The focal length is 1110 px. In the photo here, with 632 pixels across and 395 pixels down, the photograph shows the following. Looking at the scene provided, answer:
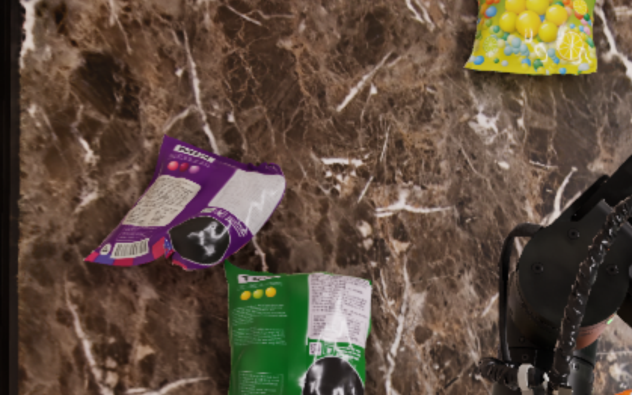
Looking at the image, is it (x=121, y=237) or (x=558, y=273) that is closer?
(x=558, y=273)

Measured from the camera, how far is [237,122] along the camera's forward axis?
106.7 centimetres

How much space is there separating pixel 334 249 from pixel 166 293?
154 millimetres

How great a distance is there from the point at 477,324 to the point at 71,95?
0.44 m

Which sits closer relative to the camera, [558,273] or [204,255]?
[558,273]

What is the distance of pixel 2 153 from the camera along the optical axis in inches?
42.76

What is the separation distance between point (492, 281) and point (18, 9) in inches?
21.10

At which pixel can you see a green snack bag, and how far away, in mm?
[323,349], 939 mm

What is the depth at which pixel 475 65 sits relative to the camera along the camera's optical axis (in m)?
1.06

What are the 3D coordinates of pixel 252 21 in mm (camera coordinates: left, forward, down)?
(63, 1111, -175)

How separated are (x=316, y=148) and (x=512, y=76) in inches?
8.21

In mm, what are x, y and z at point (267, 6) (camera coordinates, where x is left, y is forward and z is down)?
(49, 1118, -192)

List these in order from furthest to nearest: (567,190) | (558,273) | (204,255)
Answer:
(567,190) → (204,255) → (558,273)

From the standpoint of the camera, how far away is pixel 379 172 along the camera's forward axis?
1046 mm

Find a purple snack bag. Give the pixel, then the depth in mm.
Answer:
(205, 213), 977 mm

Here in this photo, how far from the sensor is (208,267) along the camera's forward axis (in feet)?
3.31

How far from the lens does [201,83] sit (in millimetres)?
1084

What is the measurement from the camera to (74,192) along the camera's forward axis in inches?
40.95

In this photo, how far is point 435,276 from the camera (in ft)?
3.30
